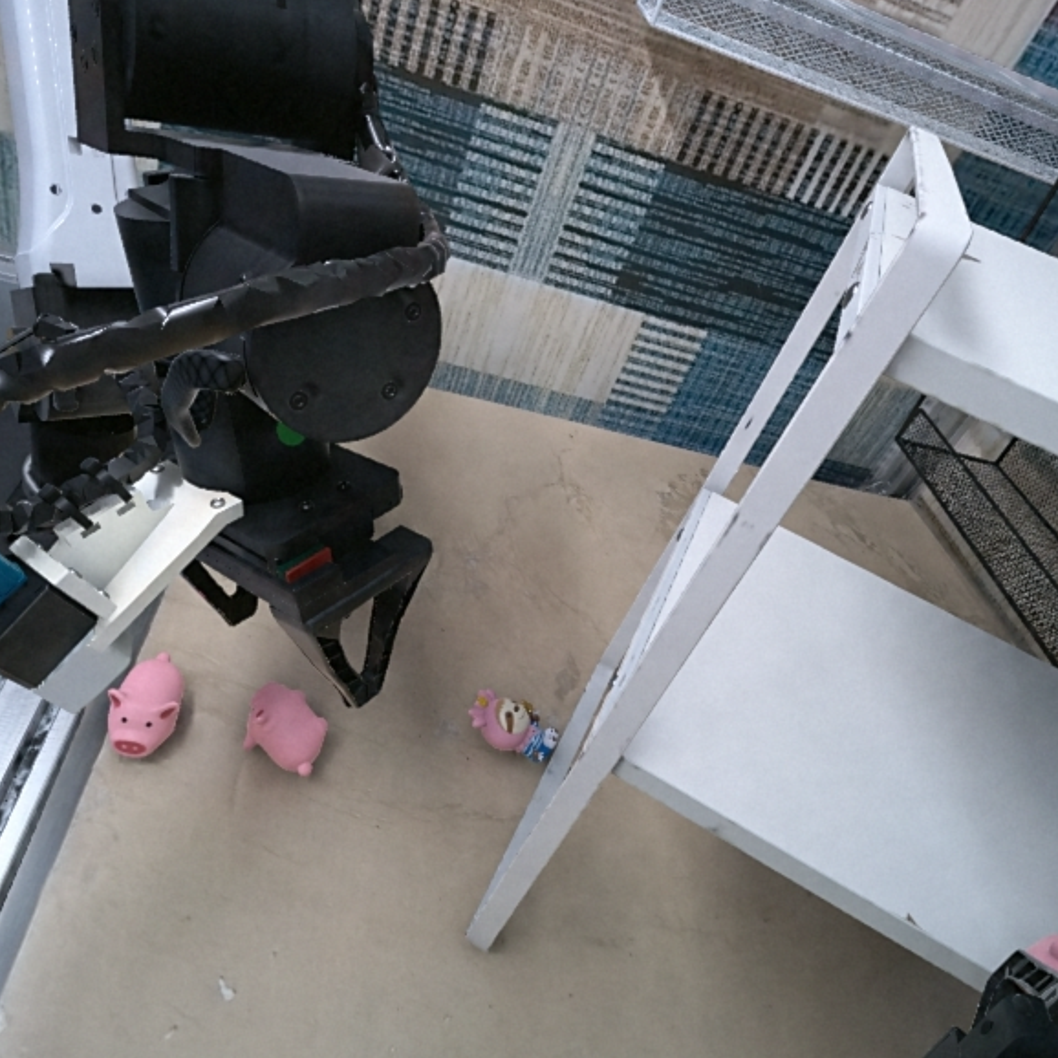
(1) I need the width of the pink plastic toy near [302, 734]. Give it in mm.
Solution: 40 mm
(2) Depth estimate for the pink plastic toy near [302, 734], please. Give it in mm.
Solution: 402 mm
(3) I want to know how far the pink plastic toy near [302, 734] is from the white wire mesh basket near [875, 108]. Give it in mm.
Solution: 596 mm
